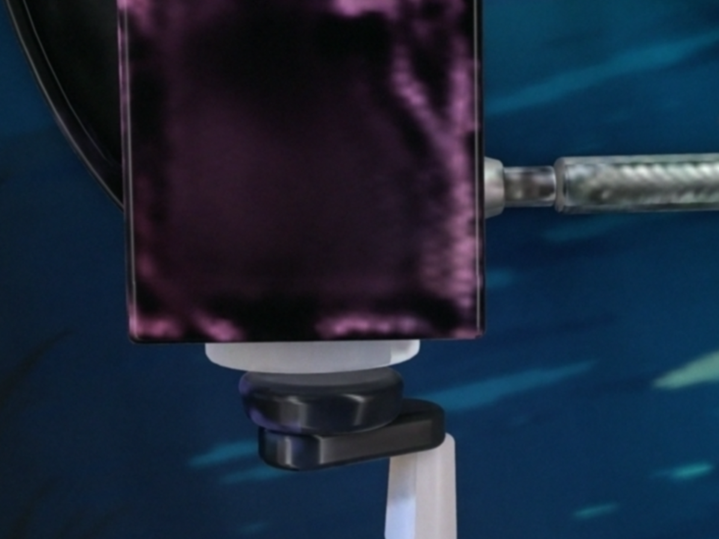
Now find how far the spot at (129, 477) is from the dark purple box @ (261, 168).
11.4 centimeters.
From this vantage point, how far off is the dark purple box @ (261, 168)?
10.5 centimeters.
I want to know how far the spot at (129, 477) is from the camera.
19.4 centimeters.
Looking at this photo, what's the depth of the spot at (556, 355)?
19.2 centimeters.
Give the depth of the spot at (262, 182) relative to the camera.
10.5 centimeters.
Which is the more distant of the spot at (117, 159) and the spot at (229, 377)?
The spot at (229, 377).
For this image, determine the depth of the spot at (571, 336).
19.1 centimeters.
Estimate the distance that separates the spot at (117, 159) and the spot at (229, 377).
5.5 centimeters.
